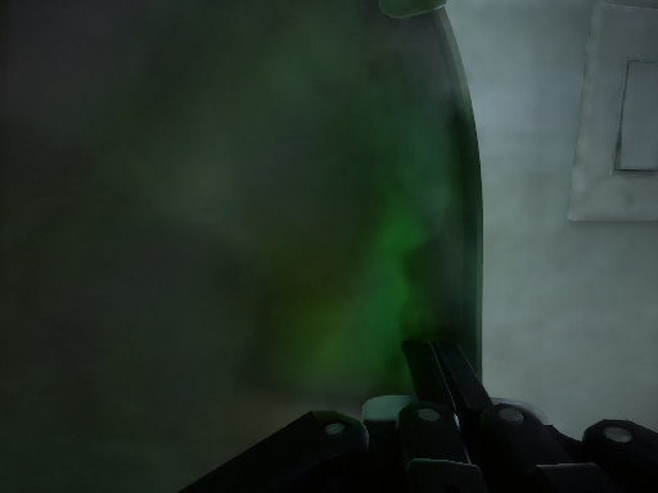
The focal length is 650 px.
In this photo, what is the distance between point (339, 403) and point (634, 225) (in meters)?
0.301

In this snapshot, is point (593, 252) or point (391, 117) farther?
point (593, 252)

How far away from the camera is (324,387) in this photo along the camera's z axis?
0.166 m

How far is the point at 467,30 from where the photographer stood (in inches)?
13.57

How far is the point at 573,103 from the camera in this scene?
37.2cm

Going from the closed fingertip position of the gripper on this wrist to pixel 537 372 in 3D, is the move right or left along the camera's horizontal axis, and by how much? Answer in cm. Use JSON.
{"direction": "right", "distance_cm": 10.3}

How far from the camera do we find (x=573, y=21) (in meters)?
0.361

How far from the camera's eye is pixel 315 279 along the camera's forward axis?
0.157m

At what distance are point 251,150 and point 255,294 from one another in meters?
0.034

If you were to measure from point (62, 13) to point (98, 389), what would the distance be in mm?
77

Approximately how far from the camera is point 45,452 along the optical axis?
0.454 ft

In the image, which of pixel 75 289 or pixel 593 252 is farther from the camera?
pixel 593 252

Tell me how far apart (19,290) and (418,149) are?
0.091m

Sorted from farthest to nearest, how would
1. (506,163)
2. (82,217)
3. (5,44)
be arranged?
(506,163), (82,217), (5,44)

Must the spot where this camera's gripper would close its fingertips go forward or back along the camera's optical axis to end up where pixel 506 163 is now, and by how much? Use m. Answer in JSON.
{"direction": "forward", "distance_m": 0.196}

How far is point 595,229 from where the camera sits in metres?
0.393

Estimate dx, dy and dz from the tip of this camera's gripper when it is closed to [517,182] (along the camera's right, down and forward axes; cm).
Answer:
(8.2, -6.9, 20.0)

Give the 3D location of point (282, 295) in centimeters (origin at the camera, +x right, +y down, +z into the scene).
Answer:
(-1.1, 1.2, 15.6)

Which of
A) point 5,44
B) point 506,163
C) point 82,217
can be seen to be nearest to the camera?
point 5,44

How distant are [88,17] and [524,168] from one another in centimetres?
30.1

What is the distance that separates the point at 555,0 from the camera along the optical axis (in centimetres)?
35.6

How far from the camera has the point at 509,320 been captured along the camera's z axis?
0.388m

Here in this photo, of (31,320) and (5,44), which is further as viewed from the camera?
(31,320)

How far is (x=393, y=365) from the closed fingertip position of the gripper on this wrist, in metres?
0.008

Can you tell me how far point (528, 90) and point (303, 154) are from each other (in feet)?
0.840

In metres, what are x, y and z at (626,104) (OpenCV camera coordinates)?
(0.171, -0.082, 0.374)

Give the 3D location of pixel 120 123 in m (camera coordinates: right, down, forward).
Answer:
(-0.040, -0.024, 0.125)
